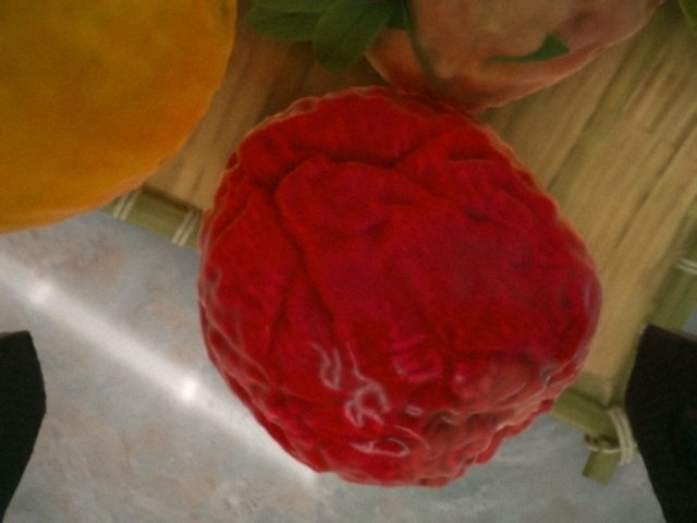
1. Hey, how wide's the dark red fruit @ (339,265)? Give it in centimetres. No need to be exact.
I'd say 6 centimetres.
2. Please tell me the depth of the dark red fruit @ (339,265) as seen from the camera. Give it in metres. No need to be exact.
The camera is 0.07 metres from the dark red fruit @ (339,265).
